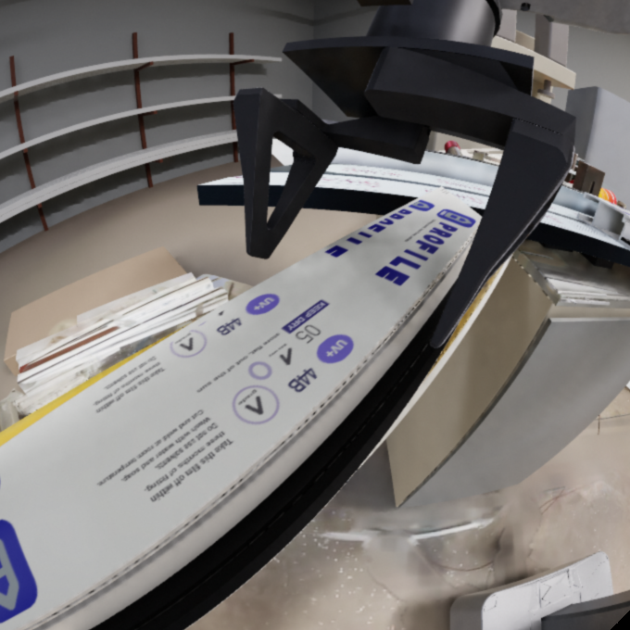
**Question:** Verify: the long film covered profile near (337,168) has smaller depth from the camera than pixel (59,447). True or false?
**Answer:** false

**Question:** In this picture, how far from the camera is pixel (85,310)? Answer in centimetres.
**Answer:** approximately 134.1 cm

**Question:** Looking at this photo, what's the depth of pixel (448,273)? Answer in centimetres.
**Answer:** approximately 16.7 cm

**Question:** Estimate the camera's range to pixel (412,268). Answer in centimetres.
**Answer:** approximately 14.6 cm

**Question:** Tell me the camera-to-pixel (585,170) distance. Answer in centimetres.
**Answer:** approximately 36.2 cm

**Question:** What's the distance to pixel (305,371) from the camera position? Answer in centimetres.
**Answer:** approximately 9.5 cm

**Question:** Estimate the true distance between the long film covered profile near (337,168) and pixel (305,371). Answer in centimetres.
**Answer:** approximately 34.9 cm

